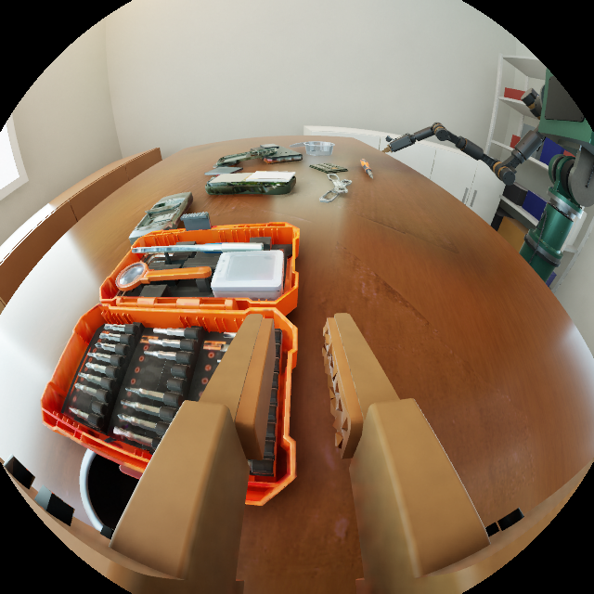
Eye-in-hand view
lateral correction for the surface at (551, 313) - Right by 250 millimeters.
the orange magnifier from gripper fingertips - 136 millimeters.
the silver extension bar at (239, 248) left/right of gripper - Left.
